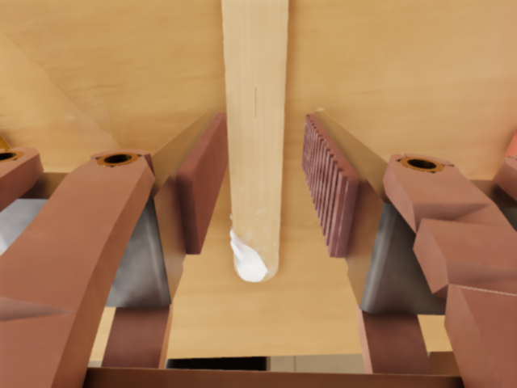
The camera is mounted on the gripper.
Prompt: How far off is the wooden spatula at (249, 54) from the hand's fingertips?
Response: 40 millimeters.

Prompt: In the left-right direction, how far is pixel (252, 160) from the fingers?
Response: Left by 6 millimeters.

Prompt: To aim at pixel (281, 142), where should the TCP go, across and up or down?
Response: Right by 8 millimeters / down by 9 millimeters.

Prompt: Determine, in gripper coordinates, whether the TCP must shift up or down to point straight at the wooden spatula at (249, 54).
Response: Up.

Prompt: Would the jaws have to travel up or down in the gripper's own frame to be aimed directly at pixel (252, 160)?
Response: Down.

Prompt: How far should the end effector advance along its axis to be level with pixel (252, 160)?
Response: 28 millimeters.

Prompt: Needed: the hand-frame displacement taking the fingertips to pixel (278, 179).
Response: Right by 7 millimeters / down by 28 millimeters / forward by 28 millimeters.

